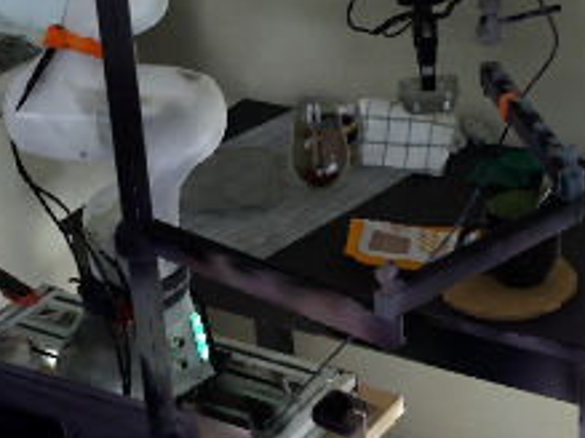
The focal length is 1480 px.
- farther from camera: the white checked towel at column 385, row 140 or the spot at pixel column 49, row 92?
A: the white checked towel at column 385, row 140 B: the spot at pixel column 49, row 92
- A
- Could you check if the glass cup at column 319, row 161 is closer to the camera than 1 m?
A: Yes B: No
- B
- I'd like to know the distance between the clear plastic container at column 410, row 100 and the white checked towel at column 385, row 140.
A: 0.23 m B: 0.15 m C: 0.35 m D: 0.10 m
- A
- The spot at pixel column 68, row 73 and the spot at pixel column 388, row 201: which one is nearer to the camera?
A: the spot at pixel column 68, row 73 B: the spot at pixel column 388, row 201
- A
- How distant is the spot at pixel column 68, row 73 from the glass cup at column 319, row 161?
A: 1.24 m B: 0.65 m
- B
- Say the depth of the clear plastic container at column 410, row 100.
A: 2.10 m B: 1.08 m
- A
